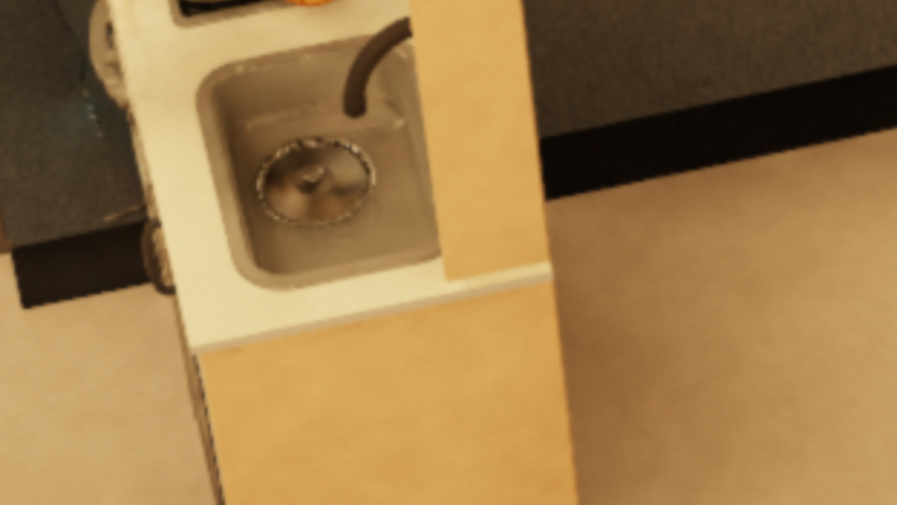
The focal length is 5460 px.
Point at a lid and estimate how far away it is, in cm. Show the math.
Position in the image: (330, 197)
Edges: (254, 181), (374, 181)
Apparent size = 374 − 254 = 120 px
True size ≈ 9.6 cm
Distance = focal length × true size ÷ apparent size = 5460 × 9.6 ÷ 120 = 436.8 cm
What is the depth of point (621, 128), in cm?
513.8
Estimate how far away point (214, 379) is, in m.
4.17
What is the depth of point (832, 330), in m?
4.94
